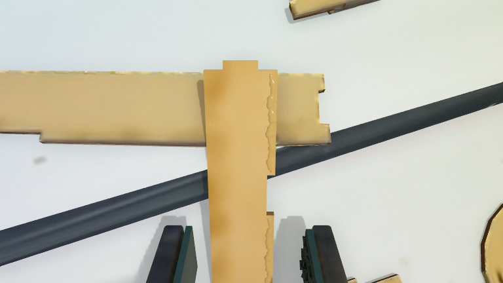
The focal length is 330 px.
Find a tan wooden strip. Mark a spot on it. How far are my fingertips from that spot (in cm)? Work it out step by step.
Where the fingertips would meet: at (247, 247), depth ≈ 10.9 cm
Tan wooden strip: at (239, 128), depth ≈ 9.8 cm
Forward = object depth − fingertip depth = 9.8 − 10.9 = -1.1 cm
Right of the fingertips ≈ -0.2 cm
Down from the fingertips ≈ -3.9 cm
Straight-line distance = √(forward² + right² + down²) = √((-1.1)² + (-0.2)² + (-3.9)²) = 4.1 cm
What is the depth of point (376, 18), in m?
0.117
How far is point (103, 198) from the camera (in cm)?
9.9
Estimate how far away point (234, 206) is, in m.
0.105
